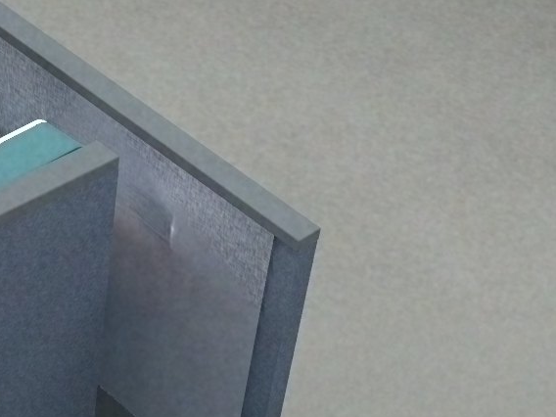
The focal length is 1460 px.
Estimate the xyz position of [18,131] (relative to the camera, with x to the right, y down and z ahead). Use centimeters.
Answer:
(-41.0, -12.1, 232.8)

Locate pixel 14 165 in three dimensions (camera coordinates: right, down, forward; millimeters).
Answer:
(-404, -65, 2259)

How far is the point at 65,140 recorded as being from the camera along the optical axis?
7.637ft

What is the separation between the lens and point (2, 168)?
88.56 inches

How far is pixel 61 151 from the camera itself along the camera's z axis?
2.305 m

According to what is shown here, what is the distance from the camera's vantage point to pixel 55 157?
2291mm

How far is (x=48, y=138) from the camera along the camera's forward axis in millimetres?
2325

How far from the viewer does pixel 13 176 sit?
2.238 m

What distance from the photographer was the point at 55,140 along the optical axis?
2324 mm

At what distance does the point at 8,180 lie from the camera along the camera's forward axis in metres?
2.229

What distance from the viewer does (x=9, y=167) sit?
225.4 cm
